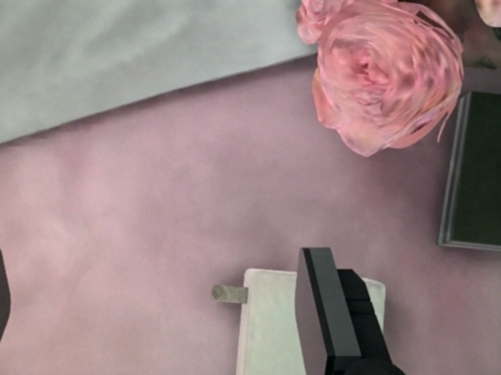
The fingertips would draw even with the point at (429, 108) after a forward move of 0.069 metres.
The point at (444, 216) is located 0.161 metres from the end effector's fingertips.
Counting only the direction the gripper points, the point at (414, 55) is ahead of the jaw tips by 0.072 metres.
